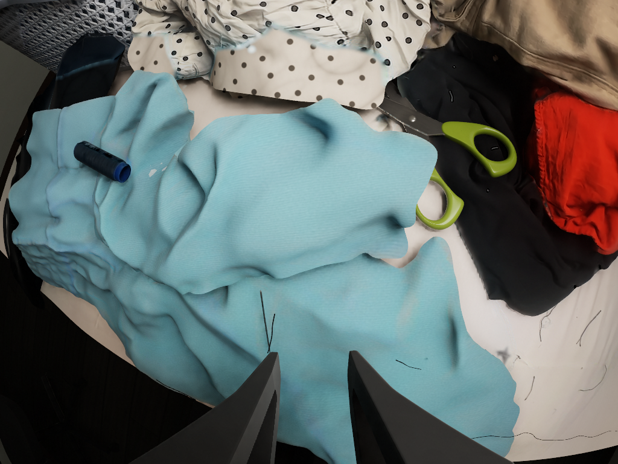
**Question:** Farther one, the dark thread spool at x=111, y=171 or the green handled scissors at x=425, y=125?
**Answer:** green handled scissors

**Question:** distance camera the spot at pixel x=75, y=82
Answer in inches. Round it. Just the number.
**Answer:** 8

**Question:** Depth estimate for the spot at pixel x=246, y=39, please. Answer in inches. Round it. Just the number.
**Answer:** 7

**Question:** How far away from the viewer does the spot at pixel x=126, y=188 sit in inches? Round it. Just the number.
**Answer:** 8

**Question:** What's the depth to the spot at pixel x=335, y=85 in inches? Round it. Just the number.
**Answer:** 8

